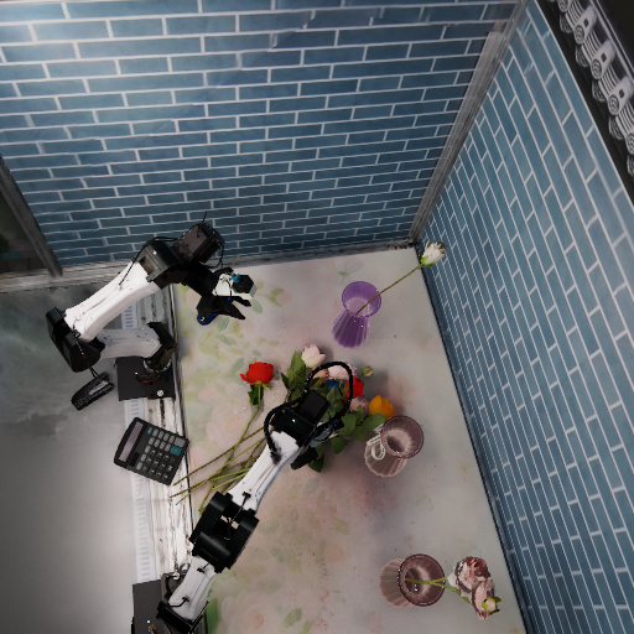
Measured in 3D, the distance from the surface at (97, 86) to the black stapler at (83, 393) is 74 centimeters.
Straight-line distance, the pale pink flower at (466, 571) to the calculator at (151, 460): 76 centimeters.
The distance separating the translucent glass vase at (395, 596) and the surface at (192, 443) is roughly 59 centimeters.
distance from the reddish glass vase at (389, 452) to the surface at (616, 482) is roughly 46 centimeters
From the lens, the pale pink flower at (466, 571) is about 114 centimeters away.
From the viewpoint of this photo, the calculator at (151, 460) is 148 centimeters away.
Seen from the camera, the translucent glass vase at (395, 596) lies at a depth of 133 centimeters.
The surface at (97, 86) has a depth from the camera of 115 centimeters.
